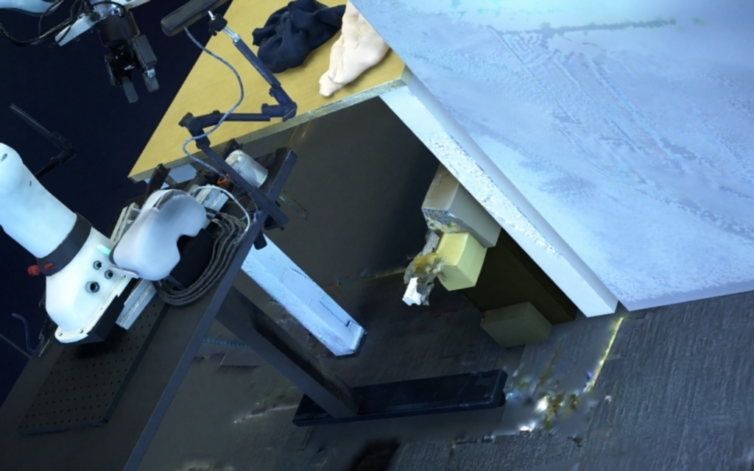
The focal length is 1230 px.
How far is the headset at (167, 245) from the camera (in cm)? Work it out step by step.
Physical span ≈ 17.5 cm
Edge pixels: (145, 278), (198, 202)
Span in pixels = √((198 − 145)² + (278 − 202)²) = 93 px
Distance from the camera = focal length × physical span / span in pixels = 1230 × 17.5 / 93 = 231.5 cm
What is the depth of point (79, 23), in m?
2.27
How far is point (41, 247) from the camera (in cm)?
232.5
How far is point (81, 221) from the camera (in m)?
2.37
